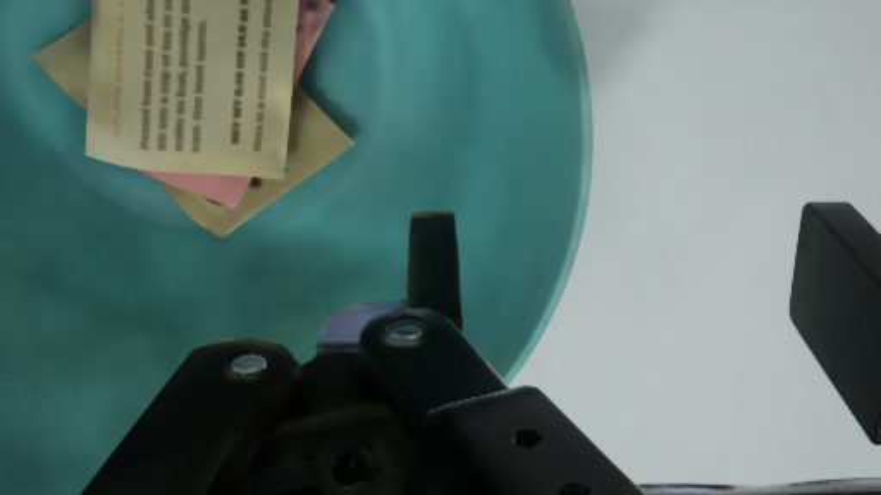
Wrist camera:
jaw tip to the pink packet near [195, 183] distance: 4.7 inches
end effector lateral offset to the spot at [21, 258]: left 5.3 inches
in-plane offset from the gripper's centerline to the spot at [501, 356]: left 0.7 inches, down 1.5 inches
